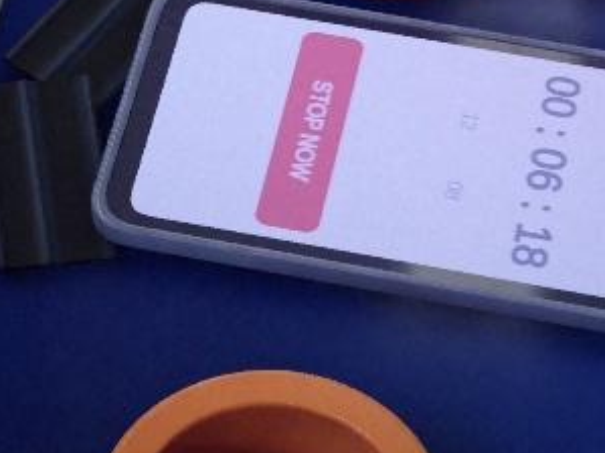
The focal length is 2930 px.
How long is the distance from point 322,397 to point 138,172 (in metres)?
0.105

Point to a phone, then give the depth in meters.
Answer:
(324, 185), 0.711 meters

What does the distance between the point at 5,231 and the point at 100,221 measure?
2.4 cm

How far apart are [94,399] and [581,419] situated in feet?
0.374

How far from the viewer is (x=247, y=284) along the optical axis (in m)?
0.705

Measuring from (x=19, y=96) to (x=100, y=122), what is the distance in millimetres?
21

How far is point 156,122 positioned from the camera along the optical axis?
28.39 inches

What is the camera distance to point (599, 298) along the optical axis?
2.274 ft

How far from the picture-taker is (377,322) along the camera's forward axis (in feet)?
2.295

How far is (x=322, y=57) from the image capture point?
28.88 inches

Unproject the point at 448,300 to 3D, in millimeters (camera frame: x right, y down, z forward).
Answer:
(35, 18, 696)

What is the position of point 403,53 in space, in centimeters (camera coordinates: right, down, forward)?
(2.5, -4.3, 73.5)

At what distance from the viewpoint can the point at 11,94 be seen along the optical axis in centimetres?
73.0

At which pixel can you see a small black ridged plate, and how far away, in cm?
(49,122), 72.6 cm

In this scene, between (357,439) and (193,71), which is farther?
(193,71)

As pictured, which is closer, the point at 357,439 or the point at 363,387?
the point at 357,439

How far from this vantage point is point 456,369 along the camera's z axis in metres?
0.692

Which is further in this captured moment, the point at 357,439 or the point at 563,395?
the point at 563,395

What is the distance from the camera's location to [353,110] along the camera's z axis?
0.724 metres
